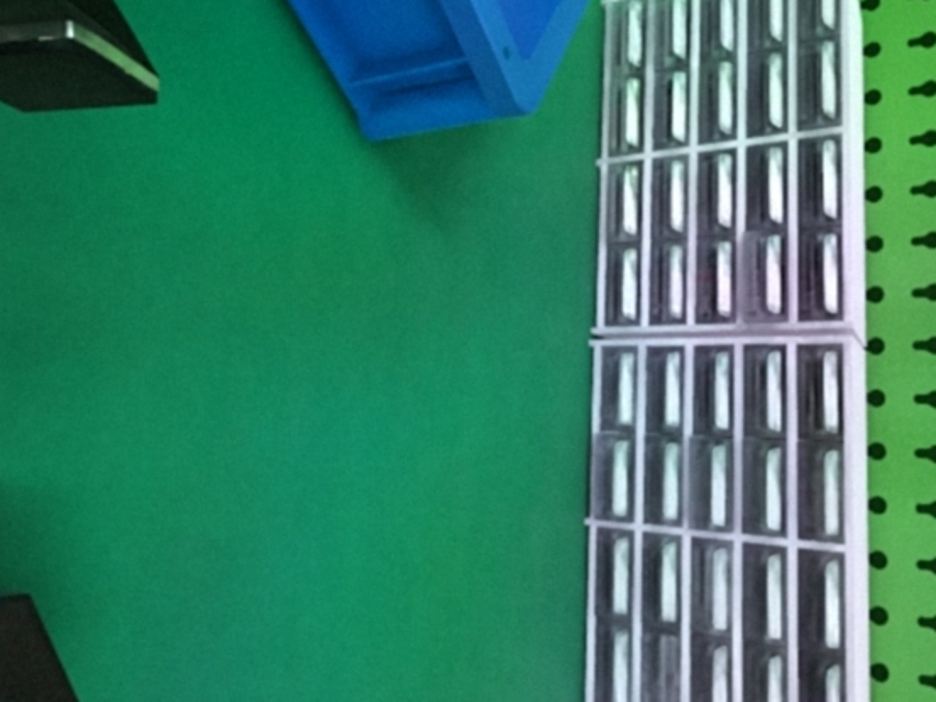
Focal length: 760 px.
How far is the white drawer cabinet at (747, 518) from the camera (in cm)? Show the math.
Actual size ≈ 22.8 cm
Endpoints: (585, 518), (866, 518)
Apparent size = 866 - 585 = 281 px
Depth = focal length · actual size / apparent size = 760 · 22.8 / 281 = 61.7 cm
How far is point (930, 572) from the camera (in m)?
0.681
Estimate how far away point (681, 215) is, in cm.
66.9
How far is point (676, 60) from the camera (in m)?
0.690
